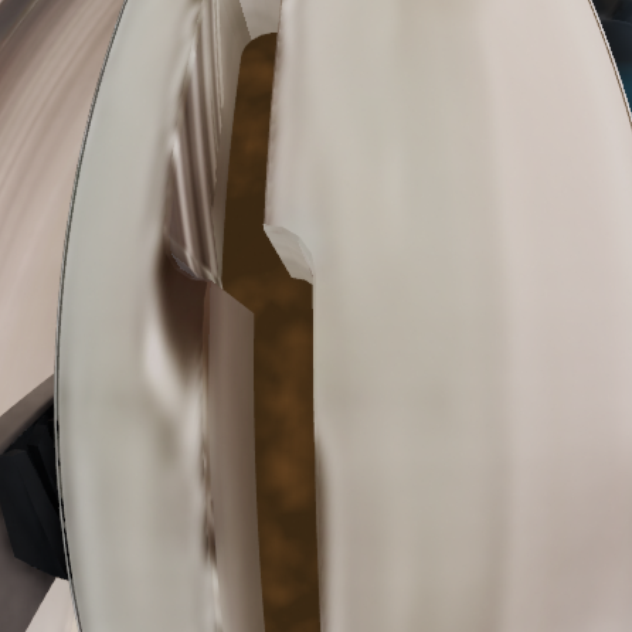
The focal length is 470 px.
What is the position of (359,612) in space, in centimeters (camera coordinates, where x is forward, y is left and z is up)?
(4.2, -0.4, -3.1)

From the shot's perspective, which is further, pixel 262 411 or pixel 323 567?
pixel 262 411

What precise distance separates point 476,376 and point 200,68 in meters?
0.054

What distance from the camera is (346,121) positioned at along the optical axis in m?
0.051

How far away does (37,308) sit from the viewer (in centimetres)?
12.8

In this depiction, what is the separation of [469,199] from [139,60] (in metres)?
0.048

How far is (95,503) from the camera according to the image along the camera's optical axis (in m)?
0.046

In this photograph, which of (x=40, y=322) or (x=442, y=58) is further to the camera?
(x=40, y=322)

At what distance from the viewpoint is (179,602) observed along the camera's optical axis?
0.143 ft

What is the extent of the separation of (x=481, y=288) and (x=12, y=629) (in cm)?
6.6

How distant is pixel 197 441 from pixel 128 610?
0.076 ft

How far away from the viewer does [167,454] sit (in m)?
0.047

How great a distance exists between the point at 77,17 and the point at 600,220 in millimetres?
204

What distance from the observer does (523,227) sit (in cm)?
4.7

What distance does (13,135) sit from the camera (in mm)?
142

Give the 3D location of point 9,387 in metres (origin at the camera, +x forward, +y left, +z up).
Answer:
(0.124, 0.097, -0.020)

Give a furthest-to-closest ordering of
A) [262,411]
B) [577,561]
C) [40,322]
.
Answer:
[40,322] > [262,411] > [577,561]

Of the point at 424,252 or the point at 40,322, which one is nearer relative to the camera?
the point at 424,252

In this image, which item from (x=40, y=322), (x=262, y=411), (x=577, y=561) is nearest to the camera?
(x=577, y=561)

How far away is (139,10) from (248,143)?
0.030 m

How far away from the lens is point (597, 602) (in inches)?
1.53

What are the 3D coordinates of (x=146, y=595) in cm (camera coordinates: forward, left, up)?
(4.4, 2.0, -3.1)

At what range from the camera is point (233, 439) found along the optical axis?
0.184 ft
